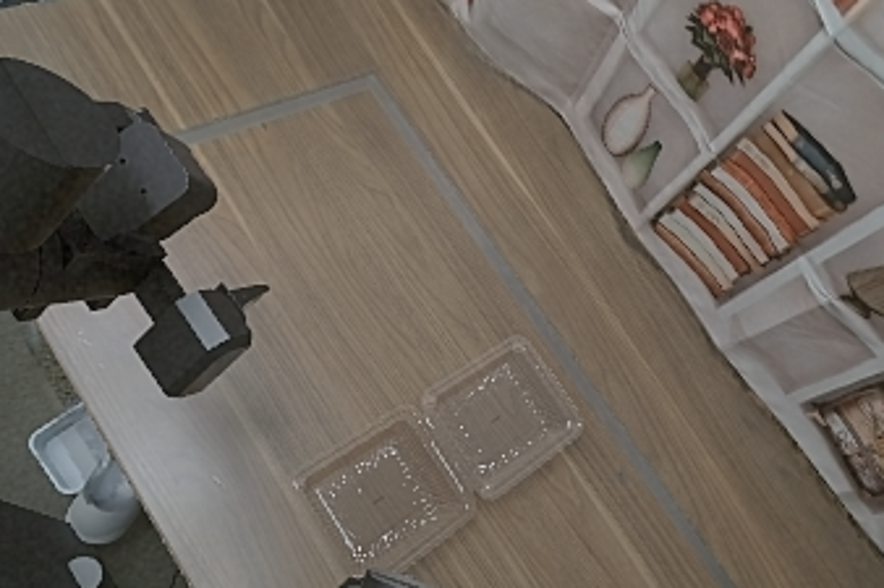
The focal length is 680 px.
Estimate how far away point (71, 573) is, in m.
1.027
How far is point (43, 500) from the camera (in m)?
1.318
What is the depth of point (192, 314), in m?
0.380
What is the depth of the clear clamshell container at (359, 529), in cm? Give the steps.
Physical size ≈ 31.0 cm
Edge pixels: (316, 540), (561, 389)
Apparent size = √((561 − 316)² + (540 − 389)²) = 288 px
Distance from the camera = focal length × physical size ÷ apparent size = 680 × 31.0 ÷ 288 = 73.2 cm
